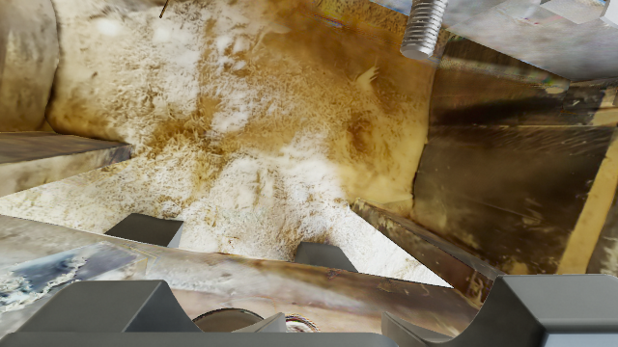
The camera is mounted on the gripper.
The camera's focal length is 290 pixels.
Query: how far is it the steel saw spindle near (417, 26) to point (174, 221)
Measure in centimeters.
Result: 82.4 cm
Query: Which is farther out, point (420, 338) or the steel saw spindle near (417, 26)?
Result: The steel saw spindle near (417, 26)
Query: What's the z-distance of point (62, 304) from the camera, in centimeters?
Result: 4.9 cm
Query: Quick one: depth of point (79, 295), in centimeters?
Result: 5.0 cm
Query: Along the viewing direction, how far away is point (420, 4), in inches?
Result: 7.9 in
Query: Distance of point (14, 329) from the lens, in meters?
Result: 0.175 m
